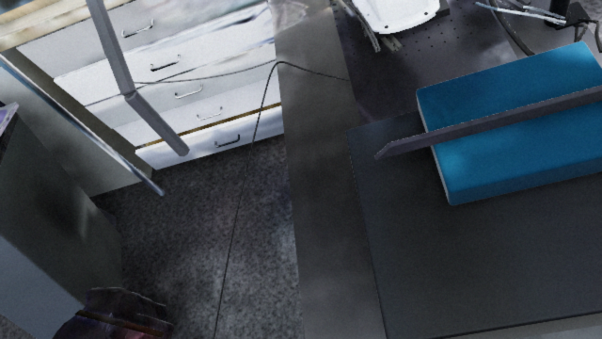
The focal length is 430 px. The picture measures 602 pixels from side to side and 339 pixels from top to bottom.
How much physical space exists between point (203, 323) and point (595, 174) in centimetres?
138.0

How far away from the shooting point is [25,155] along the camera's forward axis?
127.8cm

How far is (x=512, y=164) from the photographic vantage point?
0.532 meters

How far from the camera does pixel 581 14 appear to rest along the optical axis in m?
0.784

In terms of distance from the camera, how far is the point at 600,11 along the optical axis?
5.377ft

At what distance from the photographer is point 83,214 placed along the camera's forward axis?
62.33 inches

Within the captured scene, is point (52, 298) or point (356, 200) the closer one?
point (356, 200)

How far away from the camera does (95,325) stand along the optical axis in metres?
1.375

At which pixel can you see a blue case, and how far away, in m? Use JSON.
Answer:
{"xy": [549, 154], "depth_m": 0.523}

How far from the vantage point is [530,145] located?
1.759ft

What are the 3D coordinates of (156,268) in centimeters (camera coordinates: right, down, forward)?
(-59.2, 40.7, 175.8)

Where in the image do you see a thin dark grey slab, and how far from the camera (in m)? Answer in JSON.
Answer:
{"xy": [506, 118], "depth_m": 0.543}

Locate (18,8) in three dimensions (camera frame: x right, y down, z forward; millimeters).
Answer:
(-824, -470, 1250)

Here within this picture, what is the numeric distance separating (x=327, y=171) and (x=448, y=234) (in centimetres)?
29.7

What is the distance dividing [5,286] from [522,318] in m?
1.304

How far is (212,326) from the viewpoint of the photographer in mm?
1556

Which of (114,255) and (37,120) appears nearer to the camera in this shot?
(37,120)

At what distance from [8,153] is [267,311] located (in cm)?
93.9

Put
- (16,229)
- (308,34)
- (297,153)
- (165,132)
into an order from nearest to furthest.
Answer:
(297,153) → (165,132) → (308,34) → (16,229)
